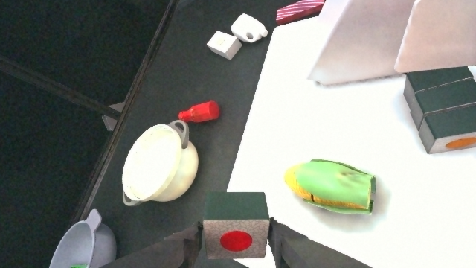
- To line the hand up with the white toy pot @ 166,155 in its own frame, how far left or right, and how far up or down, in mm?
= 130 to the left, 28 down
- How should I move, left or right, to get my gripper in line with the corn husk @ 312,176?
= right
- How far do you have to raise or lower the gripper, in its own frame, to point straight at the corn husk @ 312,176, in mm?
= 10 up
